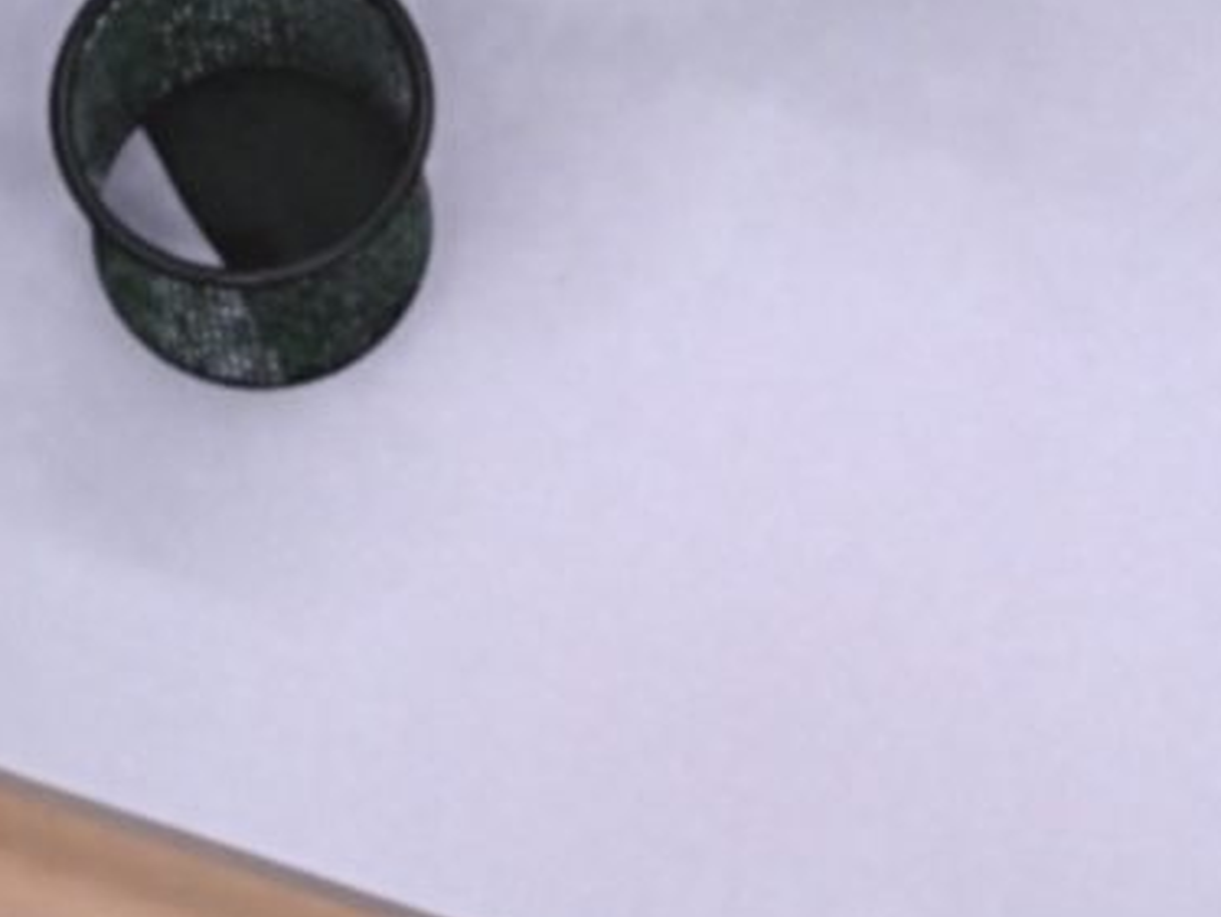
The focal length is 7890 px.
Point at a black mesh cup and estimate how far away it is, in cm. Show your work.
Location: (344, 164)
Opposite edges: (55, 158), (426, 158)
Apparent size = 426 - 55 = 371 px
Actual size ≈ 8.7 cm
Depth = focal length * actual size / apparent size = 7890 * 8.7 / 371 = 185.0 cm
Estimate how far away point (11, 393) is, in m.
1.93
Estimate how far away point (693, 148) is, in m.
1.95
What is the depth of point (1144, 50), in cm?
196.1
